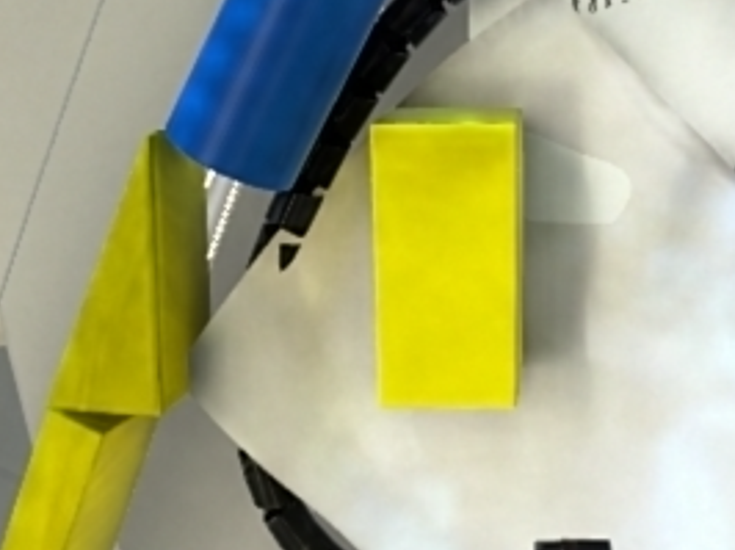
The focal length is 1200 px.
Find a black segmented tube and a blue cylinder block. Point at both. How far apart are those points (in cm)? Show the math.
Black segmented tube: at (346, 120), depth ≈ 25.5 cm
Blue cylinder block: at (272, 70), depth ≈ 23.2 cm
Difference in the image plane ≈ 1.4 cm
Depth difference = 25.5 − 23.2 = 2.3 cm
Straight-line distance = √(difference in the image plane² + depth difference²) = √(1.4² + 2.3²) = 2.7 cm
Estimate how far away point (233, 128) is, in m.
0.235
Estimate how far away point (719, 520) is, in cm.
26.1
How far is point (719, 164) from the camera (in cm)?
26.1
